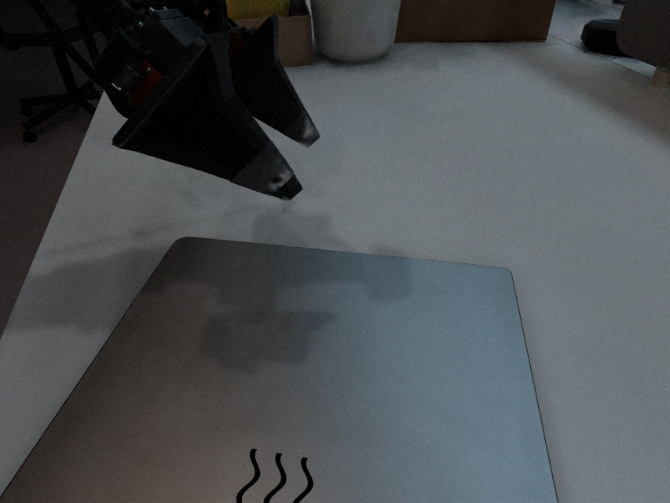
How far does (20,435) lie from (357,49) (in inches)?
24.35

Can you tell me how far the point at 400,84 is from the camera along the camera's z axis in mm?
626

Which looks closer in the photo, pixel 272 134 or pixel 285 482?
pixel 285 482

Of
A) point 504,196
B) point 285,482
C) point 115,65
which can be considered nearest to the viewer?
point 115,65

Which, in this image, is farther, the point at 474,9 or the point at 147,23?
the point at 474,9

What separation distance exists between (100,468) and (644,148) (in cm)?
52.7

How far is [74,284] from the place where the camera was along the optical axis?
32.6cm

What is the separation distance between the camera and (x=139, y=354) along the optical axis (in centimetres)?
24.8

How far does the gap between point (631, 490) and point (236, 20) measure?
657 millimetres

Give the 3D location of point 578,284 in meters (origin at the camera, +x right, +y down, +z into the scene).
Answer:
(0.163, 0.022, 0.324)

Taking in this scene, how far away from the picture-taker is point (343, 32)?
26.20 inches

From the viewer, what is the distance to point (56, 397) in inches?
10.03

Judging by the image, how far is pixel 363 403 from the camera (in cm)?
22.7

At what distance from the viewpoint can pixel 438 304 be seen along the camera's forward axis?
0.914 ft

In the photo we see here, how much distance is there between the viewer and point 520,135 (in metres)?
0.502

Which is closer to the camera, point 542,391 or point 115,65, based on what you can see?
point 115,65

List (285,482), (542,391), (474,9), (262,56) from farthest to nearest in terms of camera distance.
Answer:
(474,9), (262,56), (542,391), (285,482)

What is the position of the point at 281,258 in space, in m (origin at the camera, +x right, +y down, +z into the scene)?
(-0.036, 0.005, 0.311)

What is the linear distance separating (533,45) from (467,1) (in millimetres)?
125

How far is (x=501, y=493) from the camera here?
0.195 m

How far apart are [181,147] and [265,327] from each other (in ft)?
0.355

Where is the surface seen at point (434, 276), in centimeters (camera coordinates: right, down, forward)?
(6.2, 1.6, 29.8)

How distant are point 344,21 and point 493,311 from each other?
52.5cm
